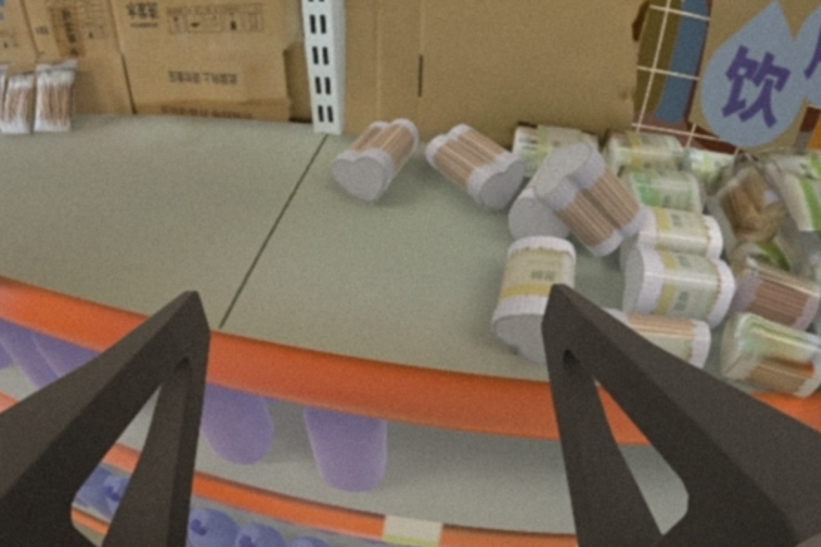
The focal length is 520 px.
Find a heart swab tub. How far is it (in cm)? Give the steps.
Pixel: (394, 137)
Opposite edges: (367, 129), (407, 160)
Apparent span = sqrt((407 - 367)^2 + (160 - 129)^2) = 51 px
Real span ≈ 4.8 cm
Depth = focal length * real span / apparent span = 520 * 4.8 / 51 = 48.9 cm
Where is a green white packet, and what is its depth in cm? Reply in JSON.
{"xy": [796, 174], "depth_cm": 32.9}
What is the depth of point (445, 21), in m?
0.457
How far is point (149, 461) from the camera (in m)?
0.087
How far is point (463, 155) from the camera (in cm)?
43.4
